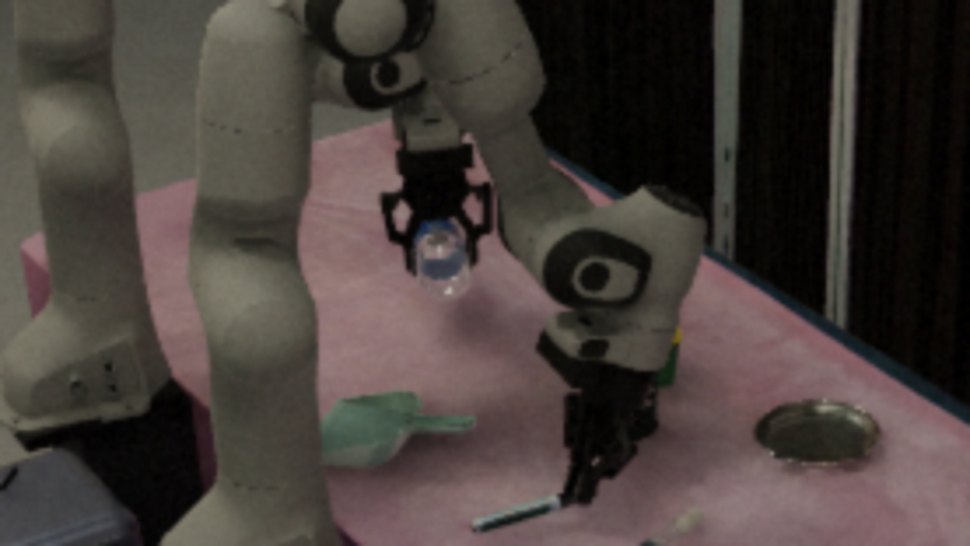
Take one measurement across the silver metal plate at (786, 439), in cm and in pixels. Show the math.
Physical size ~ 13.8 cm
Edge pixels: (753, 434), (878, 434)
Size in the image = 878 - 753 = 125 px
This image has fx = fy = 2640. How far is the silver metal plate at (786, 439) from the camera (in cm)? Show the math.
Distance from the camera = focal length * physical size / size in the image = 2640 * 13.8 / 125 = 291.5 cm
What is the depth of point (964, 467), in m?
2.864
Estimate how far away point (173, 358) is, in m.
3.234
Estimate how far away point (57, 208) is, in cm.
297.5
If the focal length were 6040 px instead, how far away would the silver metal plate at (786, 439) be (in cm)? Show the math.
Distance from the camera = focal length * physical size / size in the image = 6040 * 13.8 / 125 = 666.8 cm
